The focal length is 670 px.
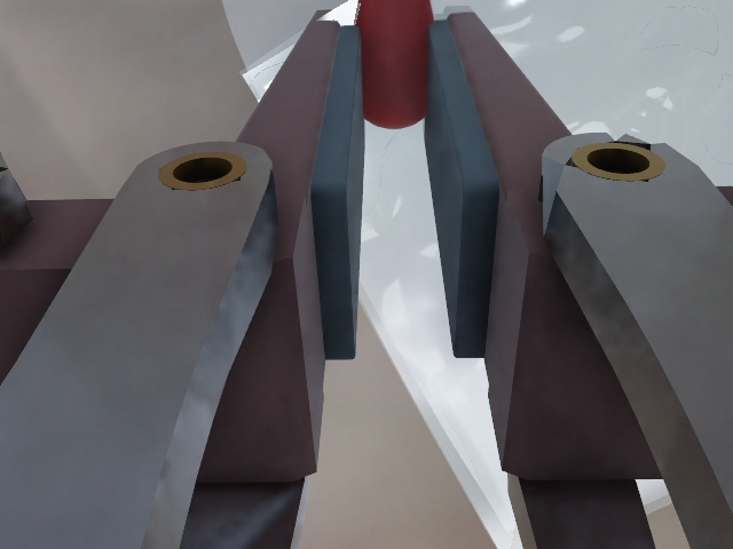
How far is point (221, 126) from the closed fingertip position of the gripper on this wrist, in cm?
4.6

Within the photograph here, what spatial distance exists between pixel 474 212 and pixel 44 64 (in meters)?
0.112

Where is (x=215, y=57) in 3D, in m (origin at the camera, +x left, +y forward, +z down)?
(0.029, 0.131, -0.042)

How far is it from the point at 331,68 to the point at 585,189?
0.158 feet

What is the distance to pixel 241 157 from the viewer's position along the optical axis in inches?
1.86

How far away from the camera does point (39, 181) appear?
14.6 cm

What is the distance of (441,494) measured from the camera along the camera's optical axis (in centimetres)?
19.0

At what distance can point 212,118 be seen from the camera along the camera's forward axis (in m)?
0.137

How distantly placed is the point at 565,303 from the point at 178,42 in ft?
0.357

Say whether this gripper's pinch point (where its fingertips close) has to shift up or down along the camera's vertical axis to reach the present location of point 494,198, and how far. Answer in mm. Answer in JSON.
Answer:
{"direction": "down", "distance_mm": 25}

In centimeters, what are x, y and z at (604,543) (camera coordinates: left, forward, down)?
(-1.8, 5.2, 2.1)

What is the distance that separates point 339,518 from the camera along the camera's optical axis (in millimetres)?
197

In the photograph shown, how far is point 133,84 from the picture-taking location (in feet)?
0.440

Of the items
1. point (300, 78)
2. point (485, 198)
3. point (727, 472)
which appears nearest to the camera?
point (727, 472)

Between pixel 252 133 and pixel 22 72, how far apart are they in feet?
0.311

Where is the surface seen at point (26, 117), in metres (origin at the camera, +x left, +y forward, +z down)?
(0.070, 0.138, -0.033)

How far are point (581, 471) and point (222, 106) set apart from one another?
0.106m

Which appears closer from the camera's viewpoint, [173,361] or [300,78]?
[173,361]

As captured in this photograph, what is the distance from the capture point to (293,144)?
61mm

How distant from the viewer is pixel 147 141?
0.460 feet

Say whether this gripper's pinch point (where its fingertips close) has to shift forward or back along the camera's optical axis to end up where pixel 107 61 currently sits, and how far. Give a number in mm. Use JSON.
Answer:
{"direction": "forward", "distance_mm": 24}

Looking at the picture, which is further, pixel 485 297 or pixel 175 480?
pixel 485 297

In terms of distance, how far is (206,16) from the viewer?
0.127m

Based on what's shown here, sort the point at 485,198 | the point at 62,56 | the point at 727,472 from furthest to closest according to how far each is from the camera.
1. the point at 62,56
2. the point at 485,198
3. the point at 727,472

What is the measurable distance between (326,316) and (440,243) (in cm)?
2.3

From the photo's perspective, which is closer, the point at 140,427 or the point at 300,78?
the point at 140,427

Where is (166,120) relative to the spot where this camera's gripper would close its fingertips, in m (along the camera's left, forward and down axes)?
(0.046, 0.030, 0.000)
